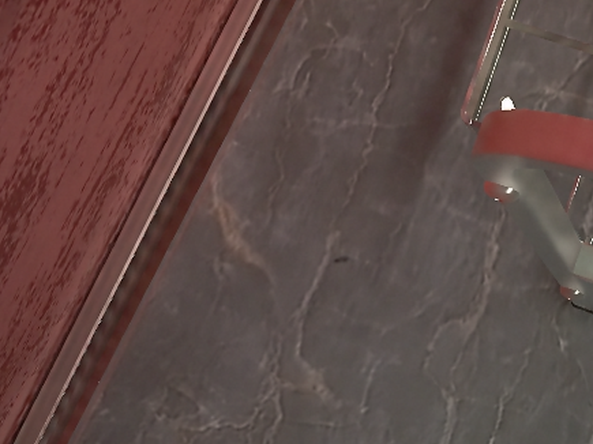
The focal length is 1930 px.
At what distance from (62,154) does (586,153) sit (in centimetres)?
39.9

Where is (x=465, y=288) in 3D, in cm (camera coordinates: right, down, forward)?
(7.4, 2.9, 84.4)

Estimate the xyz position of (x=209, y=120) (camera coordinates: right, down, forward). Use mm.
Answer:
(-41, -48, 909)

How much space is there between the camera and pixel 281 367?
0.857 metres

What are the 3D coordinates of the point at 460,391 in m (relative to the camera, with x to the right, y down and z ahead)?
(0.071, 0.074, 0.838)

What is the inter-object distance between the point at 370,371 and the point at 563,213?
0.257 m

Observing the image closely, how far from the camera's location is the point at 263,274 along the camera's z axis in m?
0.865

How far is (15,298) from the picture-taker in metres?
0.825

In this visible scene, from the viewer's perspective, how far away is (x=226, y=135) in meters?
0.878

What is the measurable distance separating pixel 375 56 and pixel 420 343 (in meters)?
0.132

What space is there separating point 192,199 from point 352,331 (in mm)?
103

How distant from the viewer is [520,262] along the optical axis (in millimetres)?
841

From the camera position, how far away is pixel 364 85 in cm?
86.8

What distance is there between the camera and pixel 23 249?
0.807 metres

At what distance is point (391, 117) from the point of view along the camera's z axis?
863 millimetres

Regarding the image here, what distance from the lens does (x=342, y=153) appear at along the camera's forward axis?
866mm
